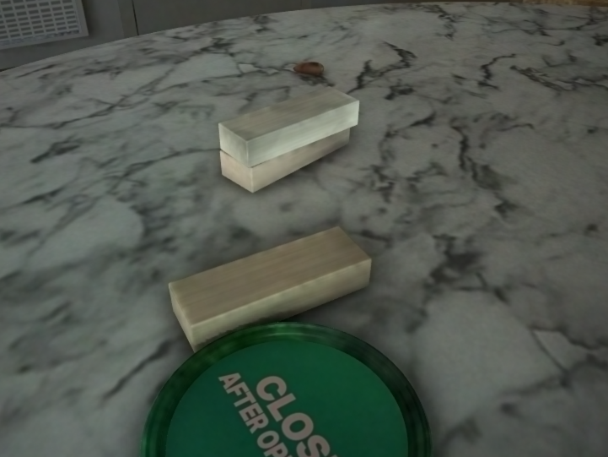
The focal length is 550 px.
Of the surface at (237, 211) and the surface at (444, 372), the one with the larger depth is the surface at (237, 211).
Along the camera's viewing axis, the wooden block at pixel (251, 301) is 19.8 cm out.
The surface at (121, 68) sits 41.0 cm from the camera.
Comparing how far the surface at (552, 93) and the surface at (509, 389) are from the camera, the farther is the surface at (552, 93).
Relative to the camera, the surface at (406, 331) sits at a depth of 20.8 cm.
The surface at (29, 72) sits 40.3 cm from the camera.
